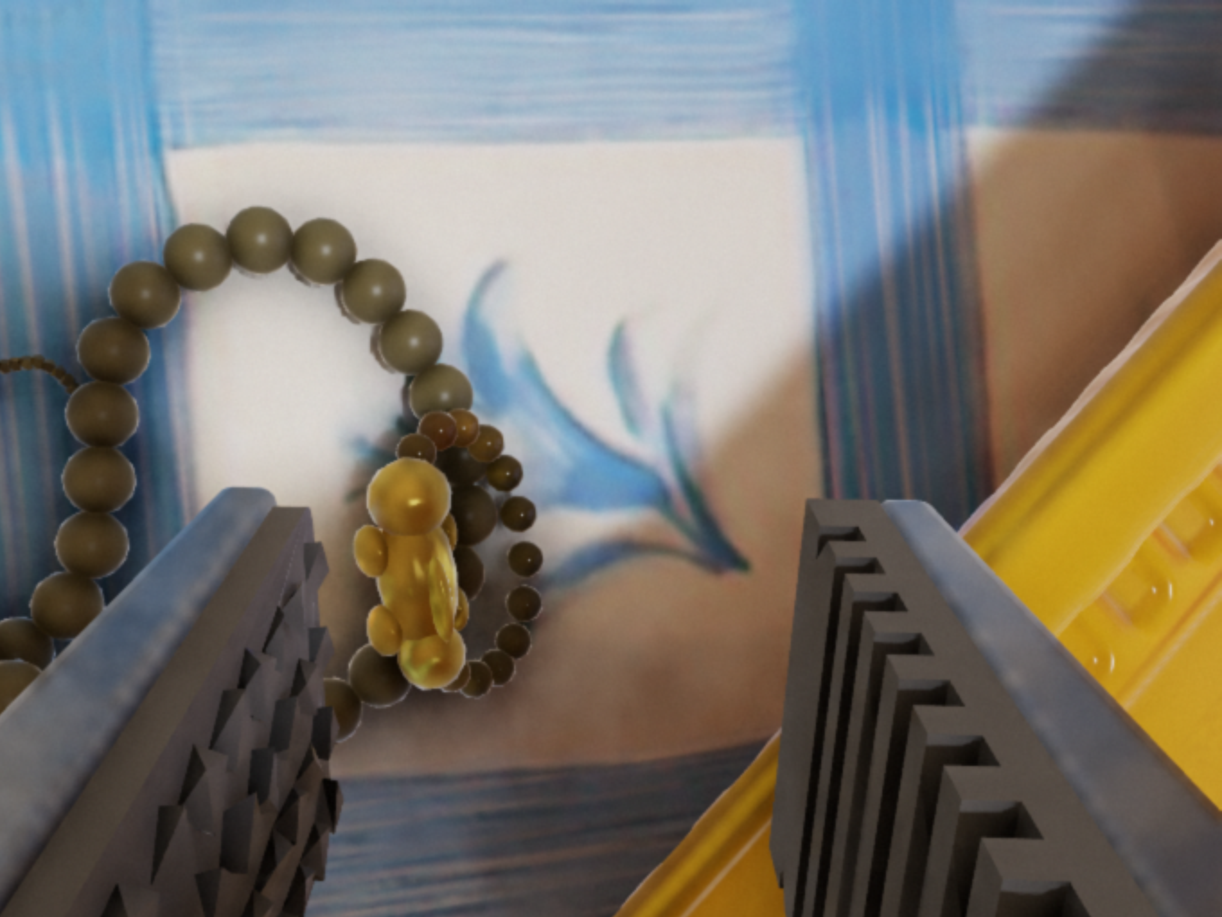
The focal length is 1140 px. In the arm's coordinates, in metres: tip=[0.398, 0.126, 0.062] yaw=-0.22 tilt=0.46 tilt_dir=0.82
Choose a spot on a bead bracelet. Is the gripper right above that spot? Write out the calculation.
Bead bracelet: pixel (392, 556)
Spot straight below the gripper: (424, 595)
Error right in the picture ≈ -0.004 m
Error up in the picture ≈ 0.004 m
Picture right, in the arm's axes = (cos(yaw), sin(yaw)) = (cos(-0.22), sin(-0.22)) = (0.976, -0.218)
Picture up, in the arm's axes = (-sin(yaw), cos(yaw)) = (0.218, 0.976)
Move = error right · picture right + error up · picture up = -0.004 · (0.976, -0.218) + 0.004 · (0.218, 0.976) = (-0.003, 0.005) m
Goal = tip + move = (0.398, 0.126) + (-0.003, 0.005) = (0.395, 0.131) m
Length of the move = √((-0.003)² + 0.005²) = 0.006 m
Lined up (within 0.02 m)? 0.006 < 0.02, so yes
